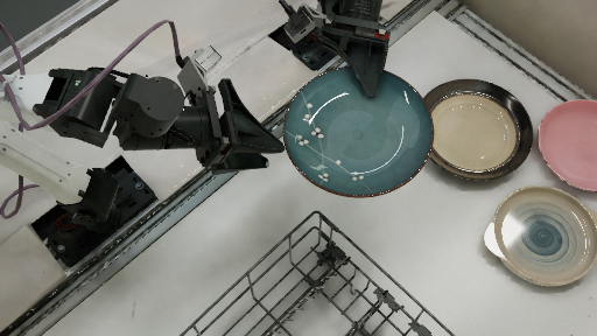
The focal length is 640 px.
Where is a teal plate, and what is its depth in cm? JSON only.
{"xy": [365, 163], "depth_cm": 90.7}
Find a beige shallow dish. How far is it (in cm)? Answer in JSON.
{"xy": [550, 225], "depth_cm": 116.5}
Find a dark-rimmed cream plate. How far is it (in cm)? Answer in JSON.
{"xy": [469, 121], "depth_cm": 127.2}
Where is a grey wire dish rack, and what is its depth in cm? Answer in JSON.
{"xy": [332, 251], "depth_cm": 107.2}
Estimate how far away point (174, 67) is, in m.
1.339
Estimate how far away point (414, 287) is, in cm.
112.8
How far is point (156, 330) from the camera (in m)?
1.102
